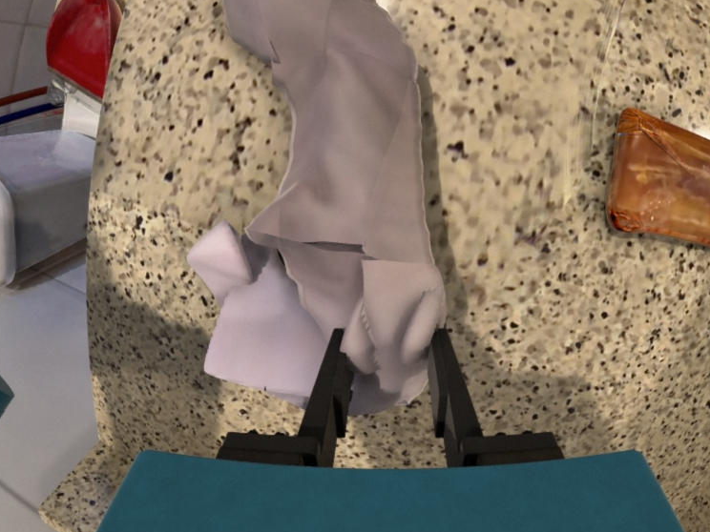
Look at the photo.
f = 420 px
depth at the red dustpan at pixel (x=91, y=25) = 675mm
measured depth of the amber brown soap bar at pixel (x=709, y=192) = 165mm
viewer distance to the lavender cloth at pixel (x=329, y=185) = 164mm
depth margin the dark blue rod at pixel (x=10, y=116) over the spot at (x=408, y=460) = 526mm
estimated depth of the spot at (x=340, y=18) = 172mm
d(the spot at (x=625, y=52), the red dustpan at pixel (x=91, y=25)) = 946mm
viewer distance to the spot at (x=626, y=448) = 248mm
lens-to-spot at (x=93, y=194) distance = 263mm
